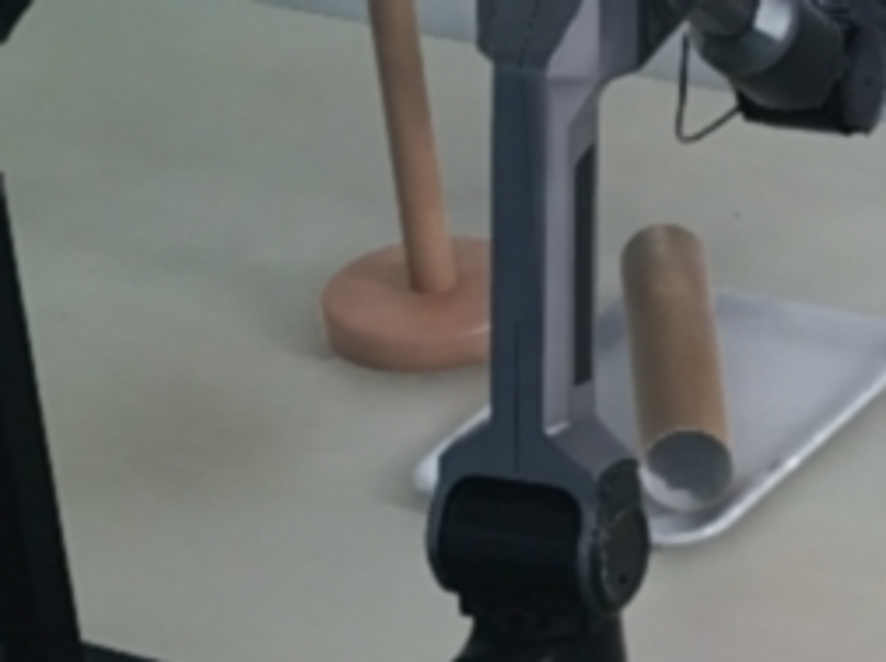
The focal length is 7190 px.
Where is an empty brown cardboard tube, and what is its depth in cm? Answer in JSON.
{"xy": [653, 264], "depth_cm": 397.3}
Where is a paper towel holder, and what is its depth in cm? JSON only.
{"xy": [400, 299], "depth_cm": 404.5}
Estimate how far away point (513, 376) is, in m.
3.449
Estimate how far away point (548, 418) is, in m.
3.448
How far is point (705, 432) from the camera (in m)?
3.804
